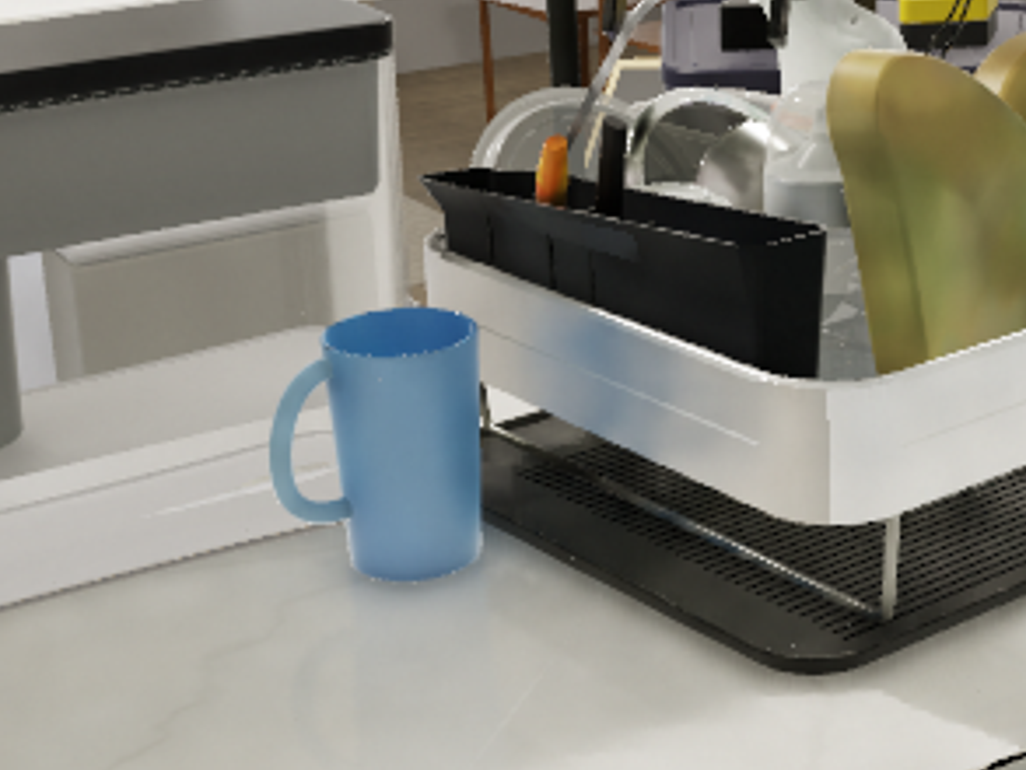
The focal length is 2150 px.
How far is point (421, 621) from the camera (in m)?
0.995
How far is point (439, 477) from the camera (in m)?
1.021
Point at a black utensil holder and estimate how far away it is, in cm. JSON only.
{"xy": [670, 260], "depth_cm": 96.4}
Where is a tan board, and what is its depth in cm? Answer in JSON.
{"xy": [926, 124], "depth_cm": 99.5}
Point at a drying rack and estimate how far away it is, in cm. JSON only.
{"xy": [971, 498], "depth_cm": 109.1}
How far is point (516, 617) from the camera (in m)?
0.995
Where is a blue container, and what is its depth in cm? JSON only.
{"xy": [418, 481], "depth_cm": 101.7}
